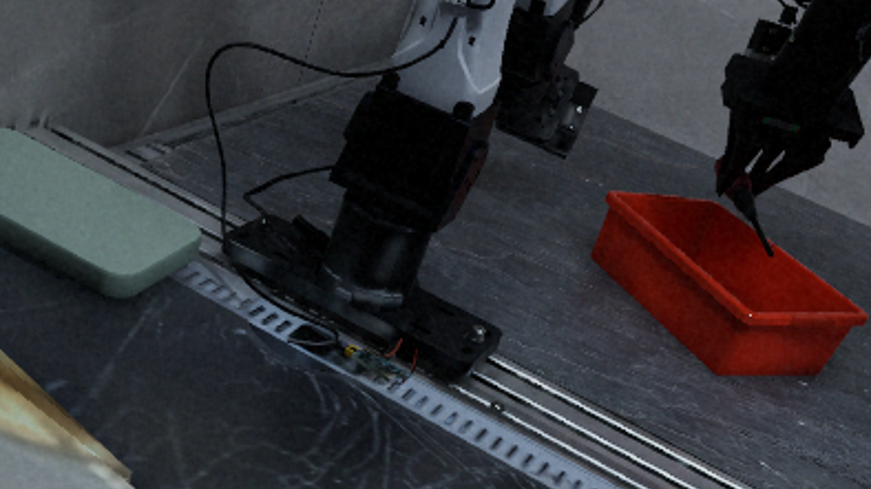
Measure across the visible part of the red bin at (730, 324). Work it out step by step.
Physical size ≈ 21.9 cm
Opposite edges: (608, 205), (823, 367)
Size in the image = √((823 − 608)² + (367 − 205)²) = 269 px
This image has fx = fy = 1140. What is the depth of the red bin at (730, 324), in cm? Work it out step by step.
Depth = focal length × physical size ÷ size in the image = 1140 × 21.9 ÷ 269 = 92.8 cm
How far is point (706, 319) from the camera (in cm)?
89.4
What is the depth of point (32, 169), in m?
0.800
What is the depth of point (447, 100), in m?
0.717
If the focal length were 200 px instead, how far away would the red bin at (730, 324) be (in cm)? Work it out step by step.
Depth = focal length × physical size ÷ size in the image = 200 × 21.9 ÷ 269 = 16.3 cm
